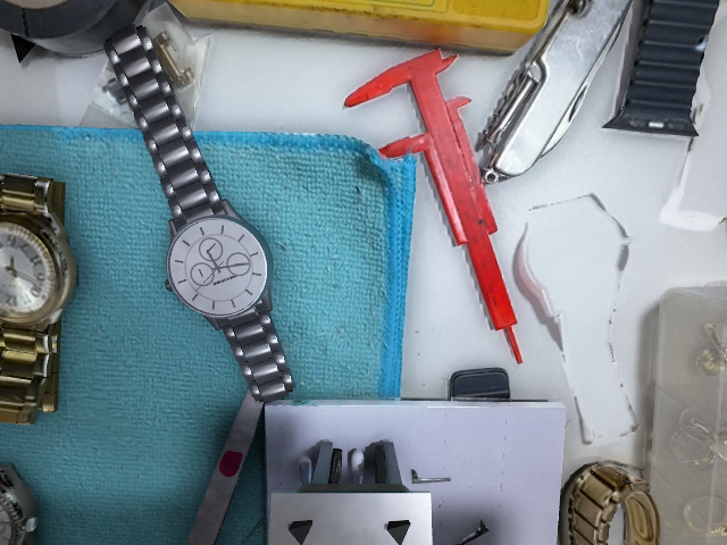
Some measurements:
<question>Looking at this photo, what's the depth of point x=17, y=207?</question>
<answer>That's 16.9 cm.</answer>
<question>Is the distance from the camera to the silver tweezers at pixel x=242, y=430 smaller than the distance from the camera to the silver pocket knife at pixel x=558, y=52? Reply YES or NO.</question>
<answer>NO</answer>
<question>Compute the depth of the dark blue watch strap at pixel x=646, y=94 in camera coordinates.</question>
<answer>It's roughly 17.2 cm from the lens.</answer>
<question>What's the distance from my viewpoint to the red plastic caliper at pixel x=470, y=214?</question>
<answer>Looks like 18.1 cm.</answer>
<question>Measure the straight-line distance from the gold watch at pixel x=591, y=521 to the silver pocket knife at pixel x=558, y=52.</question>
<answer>The distance is about 17.4 cm.</answer>
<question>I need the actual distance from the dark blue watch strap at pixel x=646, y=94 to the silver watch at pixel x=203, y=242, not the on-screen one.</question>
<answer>My estimate is 16.8 cm.</answer>
